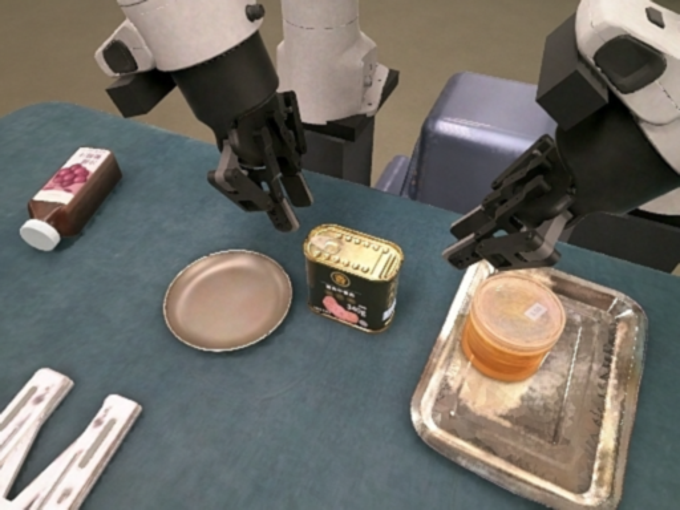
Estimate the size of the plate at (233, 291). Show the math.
Real size ≈ 13.9 cm
Edge pixels: (166, 321), (289, 280)
Apparent size = √((289 - 166)² + (321 - 280)²) = 130 px
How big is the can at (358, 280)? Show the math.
Real size ≈ 9.6 cm
Edge pixels: (305, 264), (397, 293)
Apparent size = √((397 - 305)² + (293 - 264)²) = 96 px
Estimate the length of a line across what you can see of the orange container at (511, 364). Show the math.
Real size ≈ 7.8 cm
Edge pixels: (461, 335), (538, 368)
Apparent size = √((538 - 461)² + (368 - 335)²) = 84 px
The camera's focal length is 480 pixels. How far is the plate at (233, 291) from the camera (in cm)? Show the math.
Depth = focal length × real size / apparent size = 480 × 13.9 / 130 = 51.3 cm
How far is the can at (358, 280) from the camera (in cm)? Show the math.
Depth = focal length × real size / apparent size = 480 × 9.6 / 96 = 48.0 cm
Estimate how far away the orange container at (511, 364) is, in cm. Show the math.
Depth = focal length × real size / apparent size = 480 × 7.8 / 84 = 44.6 cm
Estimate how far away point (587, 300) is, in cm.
53.9
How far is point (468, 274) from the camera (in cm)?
55.0
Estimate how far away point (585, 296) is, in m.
0.540
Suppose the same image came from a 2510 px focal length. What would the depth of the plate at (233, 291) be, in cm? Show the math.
Depth = focal length × real size / apparent size = 2510 × 13.9 / 130 = 268.4 cm
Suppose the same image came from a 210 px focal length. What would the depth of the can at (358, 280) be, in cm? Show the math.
Depth = focal length × real size / apparent size = 210 × 9.6 / 96 = 21.0 cm
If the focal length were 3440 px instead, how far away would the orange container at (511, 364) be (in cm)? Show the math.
Depth = focal length × real size / apparent size = 3440 × 7.8 / 84 = 319.4 cm
